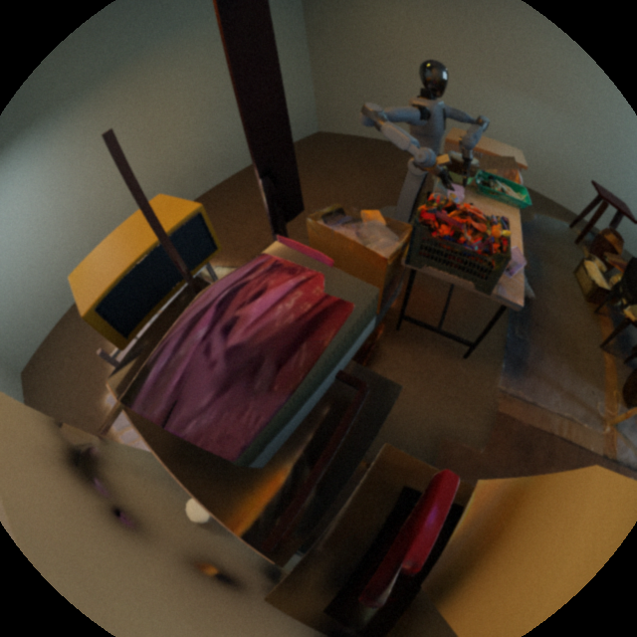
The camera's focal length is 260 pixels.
### The dark green crate near column 479, row 286 further away than the surface at column 556, row 292? (yes/no)
No

### Judging from the image, how far is the surface at column 412, row 296 from the dark green crate near column 479, row 286?
Somewhere around 2.9ft.

### how far away is the surface at column 288, row 213 from the camera in this shot
Roughly 5.9ft.

### If I'm looking through this camera, how far away is the surface at column 259, row 240?
Somewhere near 7.8ft.

### Relative to the camera, is the surface at column 412, row 296 nearer than the surface at column 363, row 465? (yes/no)
No

